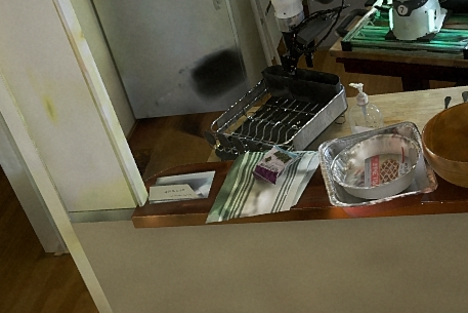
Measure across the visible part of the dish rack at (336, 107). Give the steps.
Actual span ≈ 40.6 cm
Edges: (217, 118), (344, 111)
Apparent span = √((344 - 217)² + (118 - 111)²) = 127 px
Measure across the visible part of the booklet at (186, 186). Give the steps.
Actual span ≈ 18.5 cm
Edges: (149, 191), (211, 184)
Apparent span = √((211 - 149)² + (191 - 184)²) = 62 px
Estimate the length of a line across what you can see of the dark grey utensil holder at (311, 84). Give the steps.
Actual span ≈ 10.5 cm
Edges: (297, 100), (303, 68)
Apparent span = √((303 - 297)² + (100 - 68)²) = 33 px
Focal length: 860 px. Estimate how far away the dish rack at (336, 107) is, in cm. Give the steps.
Depth = focal length × actual span / apparent span = 860 × 40.6 / 127 = 274.9 cm
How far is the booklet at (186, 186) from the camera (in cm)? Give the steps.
Depth = focal length × actual span / apparent span = 860 × 18.5 / 62 = 256.6 cm
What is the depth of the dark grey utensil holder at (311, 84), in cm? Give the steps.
Depth = focal length × actual span / apparent span = 860 × 10.5 / 33 = 273.6 cm
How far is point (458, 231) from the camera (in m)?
2.203
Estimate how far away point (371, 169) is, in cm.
224.8
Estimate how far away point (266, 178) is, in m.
2.298
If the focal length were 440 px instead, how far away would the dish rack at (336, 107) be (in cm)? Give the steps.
Depth = focal length × actual span / apparent span = 440 × 40.6 / 127 = 140.7 cm
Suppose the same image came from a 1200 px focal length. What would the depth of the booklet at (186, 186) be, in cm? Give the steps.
Depth = focal length × actual span / apparent span = 1200 × 18.5 / 62 = 358.1 cm
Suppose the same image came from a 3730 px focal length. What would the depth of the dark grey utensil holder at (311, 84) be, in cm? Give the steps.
Depth = focal length × actual span / apparent span = 3730 × 10.5 / 33 = 1186.8 cm
